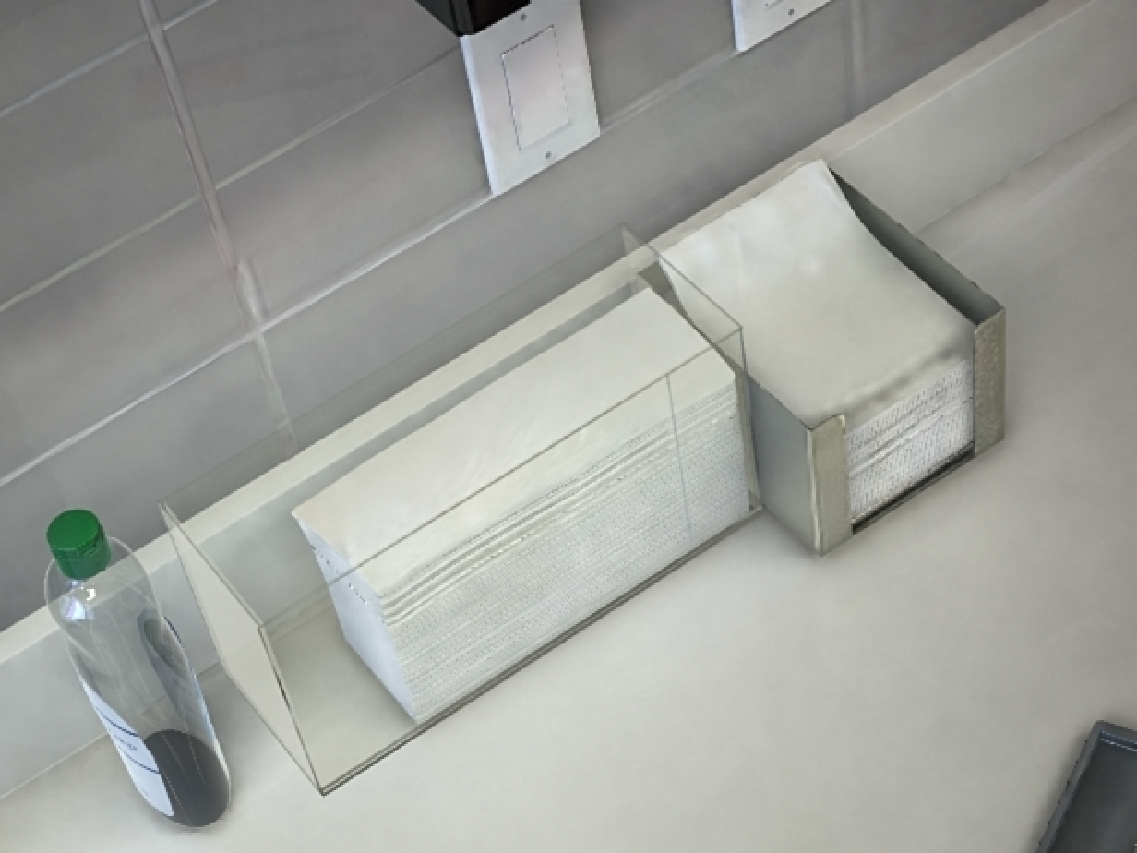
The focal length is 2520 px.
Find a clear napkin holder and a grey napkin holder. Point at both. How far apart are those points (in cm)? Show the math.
Clear napkin holder: pixel (569, 560), depth ≈ 138.4 cm
Grey napkin holder: pixel (783, 453), depth ≈ 139.8 cm
Difference in the image plane ≈ 13.4 cm
Depth difference = 139.8 - 138.4 = 1.4 cm
Total distance = √(difference in the image plane² + depth difference²) = √(13.4² + 1.4²) = 13.5 cm
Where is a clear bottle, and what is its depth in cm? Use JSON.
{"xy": [148, 695], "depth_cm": 128.8}
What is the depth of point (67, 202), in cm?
121.3
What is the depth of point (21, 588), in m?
1.355
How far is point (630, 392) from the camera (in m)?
1.369
